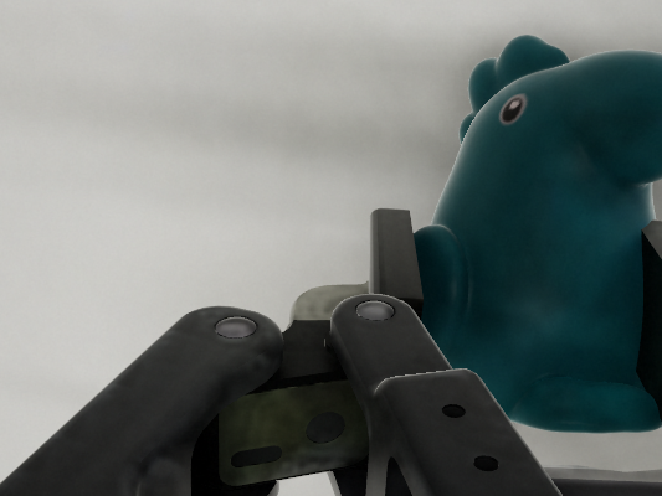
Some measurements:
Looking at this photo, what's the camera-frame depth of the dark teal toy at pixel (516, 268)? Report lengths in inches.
I'd say 6.0 inches.

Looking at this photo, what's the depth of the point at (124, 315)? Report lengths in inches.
I'd say 10.3 inches.

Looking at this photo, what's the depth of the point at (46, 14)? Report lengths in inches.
I'd say 9.4 inches.

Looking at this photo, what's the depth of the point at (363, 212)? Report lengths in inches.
I'd say 9.0 inches.

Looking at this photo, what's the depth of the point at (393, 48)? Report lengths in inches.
I'd say 8.4 inches.

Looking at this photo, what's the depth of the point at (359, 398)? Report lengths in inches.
I'd say 4.3 inches.

